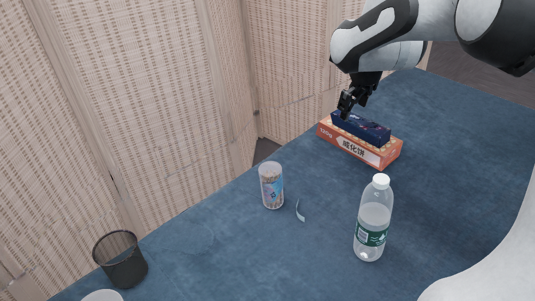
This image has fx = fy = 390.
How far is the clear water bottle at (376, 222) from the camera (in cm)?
72.3
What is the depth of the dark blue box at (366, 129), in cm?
107.9
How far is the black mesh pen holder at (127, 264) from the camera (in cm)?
83.8
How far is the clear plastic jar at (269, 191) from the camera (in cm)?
92.2
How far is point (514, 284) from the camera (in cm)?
33.5
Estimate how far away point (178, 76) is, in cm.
144.1
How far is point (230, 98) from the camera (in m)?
1.690
